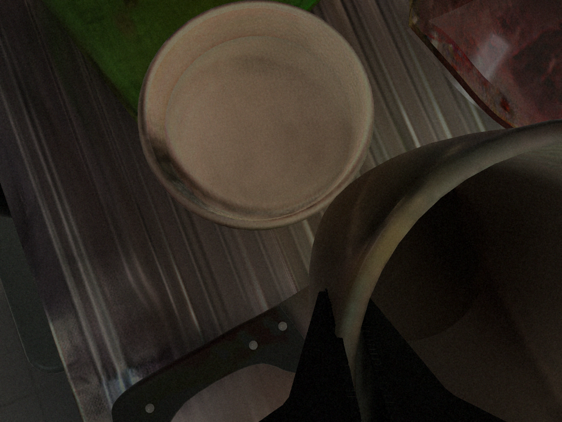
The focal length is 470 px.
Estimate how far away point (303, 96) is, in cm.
24.4
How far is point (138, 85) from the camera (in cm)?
34.9
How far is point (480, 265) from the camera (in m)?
0.158
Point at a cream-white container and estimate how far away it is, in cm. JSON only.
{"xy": [255, 115], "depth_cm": 24.3}
